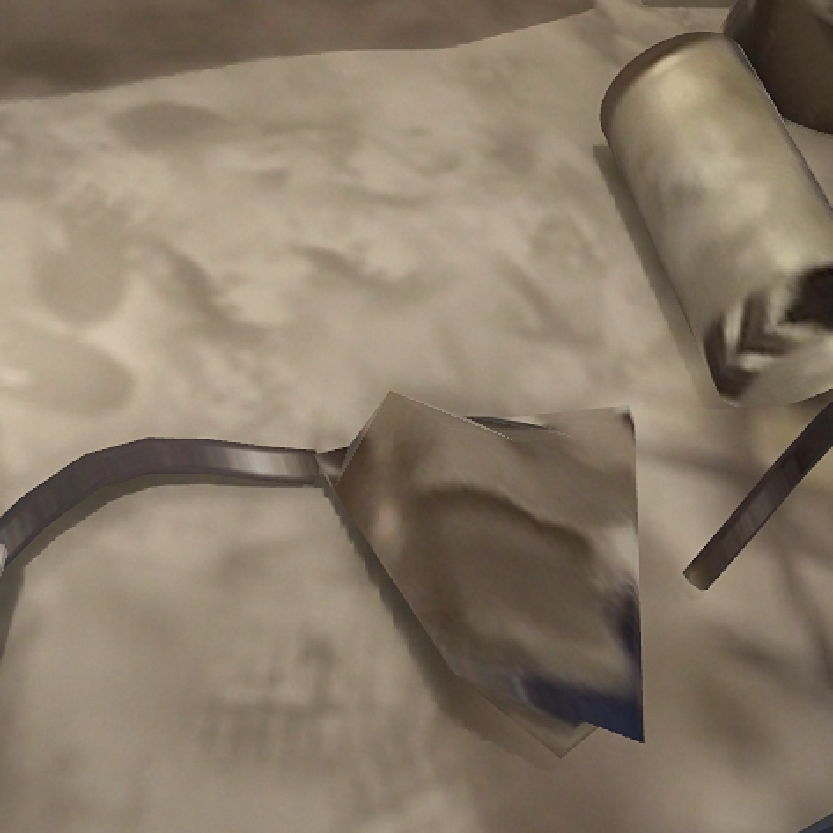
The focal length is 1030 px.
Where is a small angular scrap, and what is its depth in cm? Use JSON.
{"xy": [548, 631], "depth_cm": 13.1}
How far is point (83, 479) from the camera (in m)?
0.143
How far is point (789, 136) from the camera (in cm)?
19.4
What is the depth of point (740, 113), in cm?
19.2
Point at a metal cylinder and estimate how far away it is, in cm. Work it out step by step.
Pixel: (696, 104)
Endpoints: (636, 56), (827, 390)
Size in the image = √((827 − 636)² + (390 − 56)²) = 385 px
True size ≈ 7.5 cm
Distance from the camera = focal length × true size / size in the image = 1030 × 7.5 / 385 = 20.1 cm
